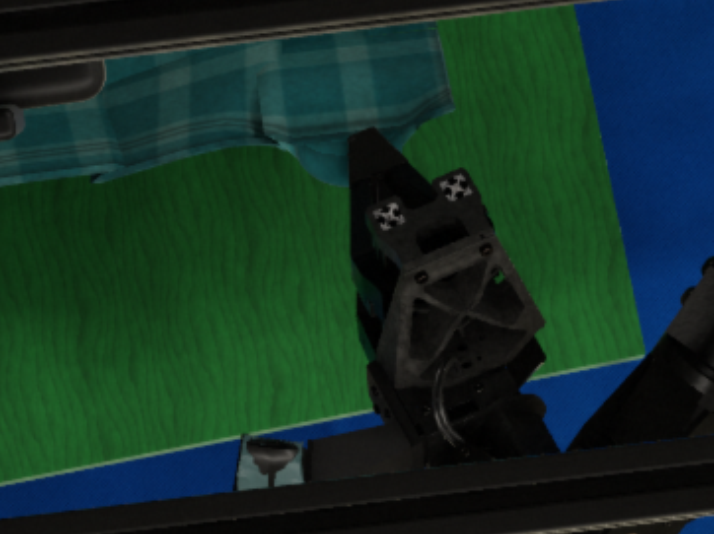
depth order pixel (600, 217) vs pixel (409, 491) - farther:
pixel (600, 217)
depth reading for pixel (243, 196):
2.24 m
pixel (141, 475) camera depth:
2.32 m
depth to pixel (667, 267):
2.32 m
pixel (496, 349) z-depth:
2.05 m
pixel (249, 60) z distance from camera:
2.17 m
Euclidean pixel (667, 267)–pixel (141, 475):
0.26 m
